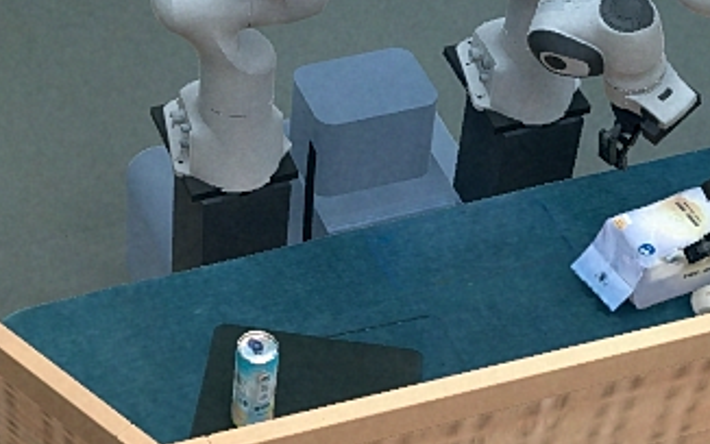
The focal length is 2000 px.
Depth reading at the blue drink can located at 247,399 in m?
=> about 2.63m
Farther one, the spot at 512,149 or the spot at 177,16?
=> the spot at 512,149
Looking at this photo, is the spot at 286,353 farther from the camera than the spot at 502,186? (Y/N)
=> N
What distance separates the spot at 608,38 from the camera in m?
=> about 2.57m
